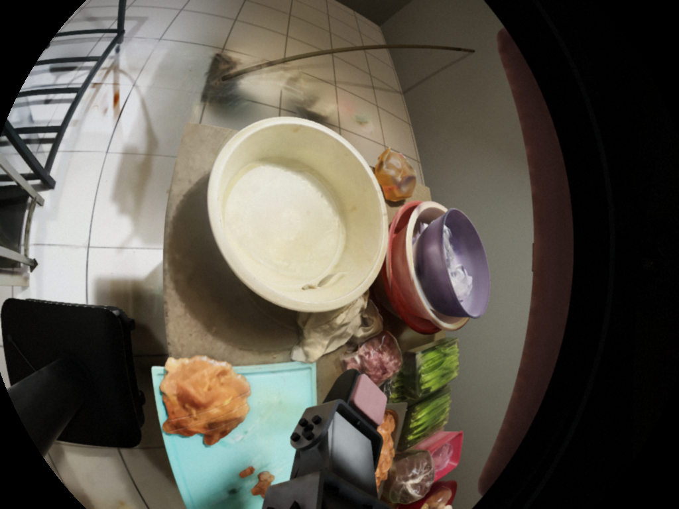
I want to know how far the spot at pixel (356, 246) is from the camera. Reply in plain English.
The spot at pixel (356, 246) sits 512 mm from the camera.

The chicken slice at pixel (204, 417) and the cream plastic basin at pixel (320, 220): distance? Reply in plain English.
The distance separating the chicken slice at pixel (204, 417) and the cream plastic basin at pixel (320, 220) is roughly 441 mm.

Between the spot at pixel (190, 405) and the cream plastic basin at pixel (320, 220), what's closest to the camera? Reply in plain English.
The nearer to the camera, of the spot at pixel (190, 405) and the cream plastic basin at pixel (320, 220), is the spot at pixel (190, 405).

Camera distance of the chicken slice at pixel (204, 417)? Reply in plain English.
The estimated depth of the chicken slice at pixel (204, 417) from the camera is 293 mm.

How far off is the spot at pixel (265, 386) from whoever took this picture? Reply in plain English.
The spot at pixel (265, 386) has a depth from the camera of 389 mm.

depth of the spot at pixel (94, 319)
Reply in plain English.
The camera is separated from the spot at pixel (94, 319) by 513 mm.

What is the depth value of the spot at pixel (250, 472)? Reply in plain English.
The spot at pixel (250, 472) appears at a camera distance of 317 mm.

